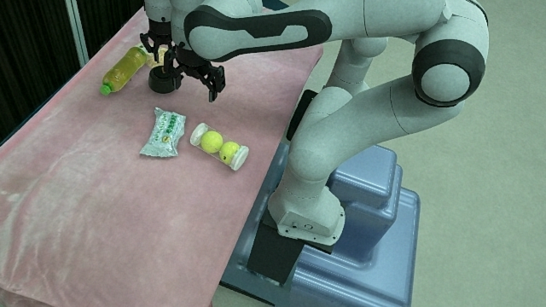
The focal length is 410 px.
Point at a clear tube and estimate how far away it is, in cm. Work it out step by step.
Position in the image: (204, 136)
Opposite edges: (193, 131), (235, 155)
Apparent size = sqrt((235 - 193)**2 + (155 - 131)**2) = 48 px
Real size ~ 14.7 cm
Distance = focal length * real size / apparent size = 410 * 14.7 / 48 = 125.6 cm
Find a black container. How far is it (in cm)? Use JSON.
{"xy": [159, 85], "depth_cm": 133.8}
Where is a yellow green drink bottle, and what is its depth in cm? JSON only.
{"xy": [127, 70], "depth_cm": 133.4}
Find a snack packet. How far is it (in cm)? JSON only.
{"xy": [172, 126], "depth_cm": 123.8}
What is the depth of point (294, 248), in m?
1.183
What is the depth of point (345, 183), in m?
1.250
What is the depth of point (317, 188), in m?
1.001
